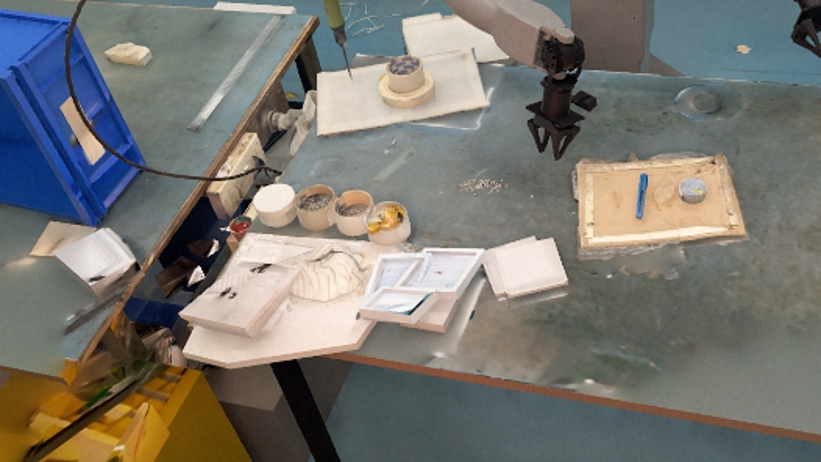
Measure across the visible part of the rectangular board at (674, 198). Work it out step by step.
Real size ≈ 31.3 cm
Edges: (579, 211), (735, 191)
Size in the image = √((735 − 579)² + (211 − 191)²) = 157 px
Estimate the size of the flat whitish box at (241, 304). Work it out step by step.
Real size ≈ 18.5 cm
Edges: (212, 329), (288, 265)
Size in the image = √((288 − 212)² + (329 − 265)²) = 99 px
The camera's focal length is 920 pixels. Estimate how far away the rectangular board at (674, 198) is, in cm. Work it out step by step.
Depth = focal length × real size / size in the image = 920 × 31.3 / 157 = 183.4 cm
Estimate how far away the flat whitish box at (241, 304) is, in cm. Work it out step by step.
Depth = focal length × real size / size in the image = 920 × 18.5 / 99 = 171.9 cm
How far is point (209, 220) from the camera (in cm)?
264.5
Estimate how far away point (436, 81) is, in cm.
222.3
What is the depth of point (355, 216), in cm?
188.1
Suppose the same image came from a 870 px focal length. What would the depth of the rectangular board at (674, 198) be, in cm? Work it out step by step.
Depth = focal length × real size / size in the image = 870 × 31.3 / 157 = 173.4 cm
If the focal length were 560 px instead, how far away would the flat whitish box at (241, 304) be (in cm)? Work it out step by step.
Depth = focal length × real size / size in the image = 560 × 18.5 / 99 = 104.6 cm
